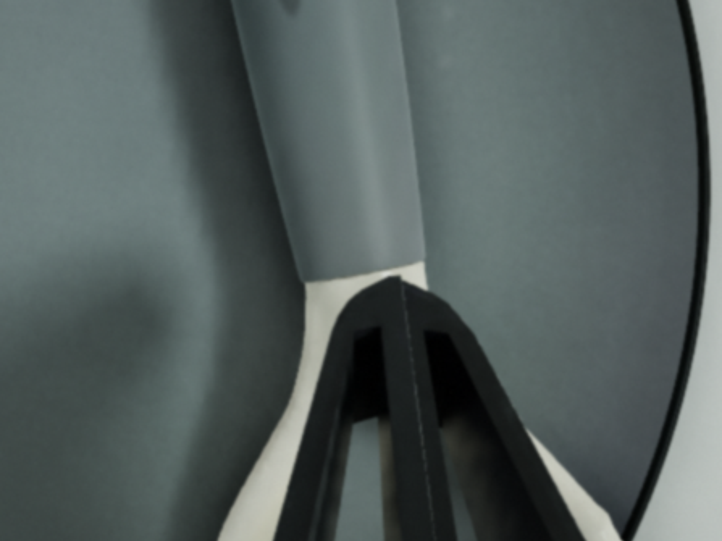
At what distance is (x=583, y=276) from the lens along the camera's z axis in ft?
0.542

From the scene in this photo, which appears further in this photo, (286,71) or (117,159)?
(117,159)

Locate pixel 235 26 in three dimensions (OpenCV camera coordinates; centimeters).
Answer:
(-1.9, -3.7, 16.5)

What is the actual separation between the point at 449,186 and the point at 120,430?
6.2 cm

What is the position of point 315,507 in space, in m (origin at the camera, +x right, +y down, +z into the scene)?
(-0.004, 0.019, 0.088)

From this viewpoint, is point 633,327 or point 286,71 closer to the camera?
point 286,71

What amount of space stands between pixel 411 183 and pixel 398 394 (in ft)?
0.169

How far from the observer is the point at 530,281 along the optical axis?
167 mm

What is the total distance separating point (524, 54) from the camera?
0.167m

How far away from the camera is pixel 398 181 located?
14.4 cm

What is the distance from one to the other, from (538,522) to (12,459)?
9.9 centimetres

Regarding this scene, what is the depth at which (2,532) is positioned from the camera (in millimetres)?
161

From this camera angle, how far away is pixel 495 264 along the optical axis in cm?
16.8

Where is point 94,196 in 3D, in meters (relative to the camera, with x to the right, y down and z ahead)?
(-0.040, -0.011, 0.162)

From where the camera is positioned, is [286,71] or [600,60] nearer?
[286,71]

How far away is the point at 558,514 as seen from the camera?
0.087 metres

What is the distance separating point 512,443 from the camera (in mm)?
95

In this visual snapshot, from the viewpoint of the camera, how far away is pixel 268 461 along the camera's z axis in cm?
15.0

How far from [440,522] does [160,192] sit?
91 millimetres

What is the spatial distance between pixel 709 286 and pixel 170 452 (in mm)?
93

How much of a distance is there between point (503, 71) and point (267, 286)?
49 millimetres
